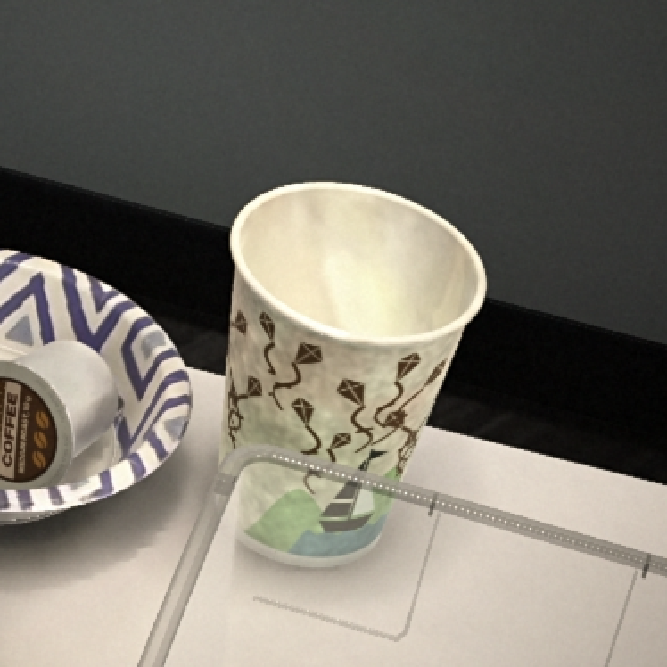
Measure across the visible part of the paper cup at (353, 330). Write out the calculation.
Real size ~ 7.9 cm
Opposite edges: (230, 322), (459, 338)
Size in the image = sqrt((459 - 230)**2 + (338 - 322)**2) = 230 px
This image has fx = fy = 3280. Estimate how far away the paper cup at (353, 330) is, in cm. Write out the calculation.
Distance from the camera = focal length * real size / size in the image = 3280 * 7.9 / 230 = 112.7 cm
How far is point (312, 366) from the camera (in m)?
1.095
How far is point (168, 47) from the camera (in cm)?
234.5
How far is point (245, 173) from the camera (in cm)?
238.7
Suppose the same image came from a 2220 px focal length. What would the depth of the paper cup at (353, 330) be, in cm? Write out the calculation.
Distance from the camera = focal length * real size / size in the image = 2220 * 7.9 / 230 = 76.3 cm
